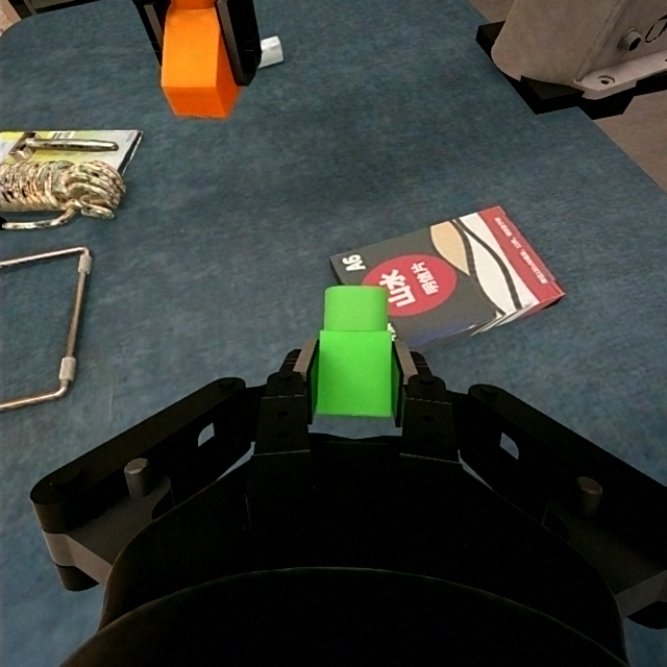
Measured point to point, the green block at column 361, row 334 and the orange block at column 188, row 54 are 0.173 m apart.
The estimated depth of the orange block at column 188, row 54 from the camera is 0.182 m.
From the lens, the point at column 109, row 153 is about 0.396 m away.
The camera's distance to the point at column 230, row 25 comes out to 0.177 m.
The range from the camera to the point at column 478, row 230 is 0.292 m.
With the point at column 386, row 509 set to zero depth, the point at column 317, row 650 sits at -0.043 m.
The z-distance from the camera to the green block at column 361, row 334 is 0.150 m.
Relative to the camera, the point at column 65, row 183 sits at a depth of 0.339 m.
